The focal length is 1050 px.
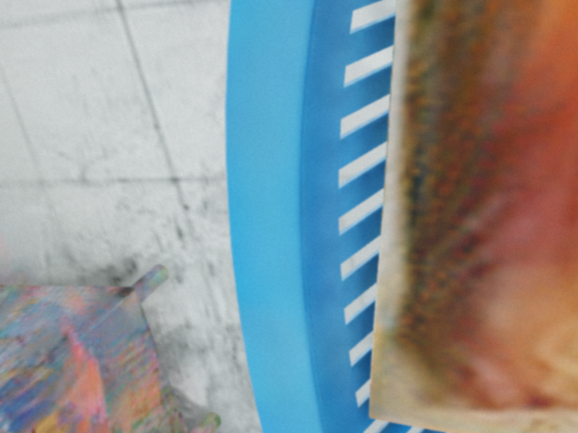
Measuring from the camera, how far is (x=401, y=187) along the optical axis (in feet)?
0.433

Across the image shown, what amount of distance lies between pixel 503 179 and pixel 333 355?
3.7 cm

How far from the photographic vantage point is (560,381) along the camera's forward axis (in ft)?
0.469

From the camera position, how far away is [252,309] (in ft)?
0.471

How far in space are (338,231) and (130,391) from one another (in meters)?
1.653

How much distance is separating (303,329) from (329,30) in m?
0.042

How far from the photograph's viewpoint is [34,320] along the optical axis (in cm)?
177.1

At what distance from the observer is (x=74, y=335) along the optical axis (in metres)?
1.681

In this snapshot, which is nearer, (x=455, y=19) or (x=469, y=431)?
(x=455, y=19)

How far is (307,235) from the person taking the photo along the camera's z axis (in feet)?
0.443

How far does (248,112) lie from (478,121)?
0.028 m

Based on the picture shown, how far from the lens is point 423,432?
0.171m

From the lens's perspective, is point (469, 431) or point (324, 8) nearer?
point (324, 8)

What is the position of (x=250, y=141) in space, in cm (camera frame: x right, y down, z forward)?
(-0.5, -0.9, 13.0)

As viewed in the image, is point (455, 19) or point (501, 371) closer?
point (455, 19)

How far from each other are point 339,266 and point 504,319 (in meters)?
0.023

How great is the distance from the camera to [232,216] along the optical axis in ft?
0.450

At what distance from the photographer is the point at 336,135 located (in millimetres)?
133

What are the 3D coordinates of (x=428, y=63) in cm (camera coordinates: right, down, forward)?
(1.6, -1.8, 12.3)

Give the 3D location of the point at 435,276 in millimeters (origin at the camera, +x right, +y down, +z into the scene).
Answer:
(19, 8, 139)
